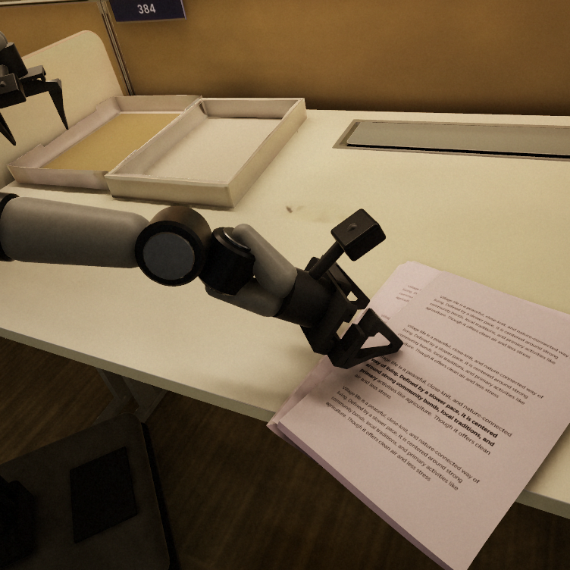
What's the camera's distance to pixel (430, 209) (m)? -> 0.765 metres.
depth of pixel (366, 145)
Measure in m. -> 0.977 metres.
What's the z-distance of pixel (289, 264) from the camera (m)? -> 0.479 metres.
